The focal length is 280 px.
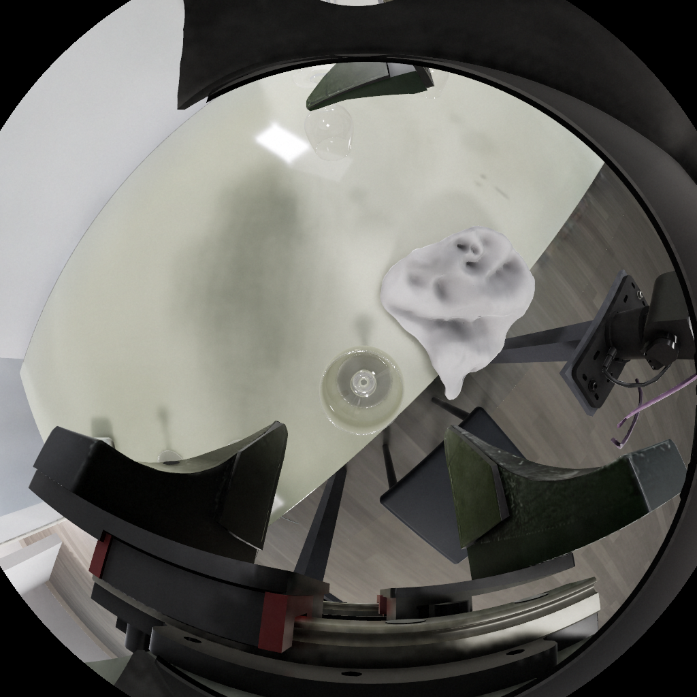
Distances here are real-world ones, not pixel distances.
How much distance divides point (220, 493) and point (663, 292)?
377mm

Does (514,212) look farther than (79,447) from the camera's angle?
Yes

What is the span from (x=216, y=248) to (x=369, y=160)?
21.8 centimetres

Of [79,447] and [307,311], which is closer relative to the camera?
[79,447]

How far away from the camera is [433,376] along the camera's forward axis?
0.279m

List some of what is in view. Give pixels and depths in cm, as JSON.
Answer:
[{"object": "tinted wine glass", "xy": [376, 388], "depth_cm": 23.4}, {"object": "white cloth", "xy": [465, 331], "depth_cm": 27.0}]

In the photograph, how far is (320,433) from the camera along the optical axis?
0.931 ft

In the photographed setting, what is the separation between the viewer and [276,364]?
0.291 m

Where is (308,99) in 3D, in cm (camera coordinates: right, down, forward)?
(-2.8, -17.4, 14.3)

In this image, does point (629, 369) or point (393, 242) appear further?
point (629, 369)

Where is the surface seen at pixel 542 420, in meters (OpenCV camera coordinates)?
(0.807, 0.301, 0.958)

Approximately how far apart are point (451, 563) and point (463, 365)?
1208mm

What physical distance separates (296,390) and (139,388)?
224 millimetres

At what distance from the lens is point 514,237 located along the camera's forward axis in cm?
28.1

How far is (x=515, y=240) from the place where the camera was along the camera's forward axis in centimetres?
28.1

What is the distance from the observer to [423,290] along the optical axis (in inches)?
9.98

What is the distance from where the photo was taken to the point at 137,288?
1.023ft

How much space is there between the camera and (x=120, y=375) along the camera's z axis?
0.306m
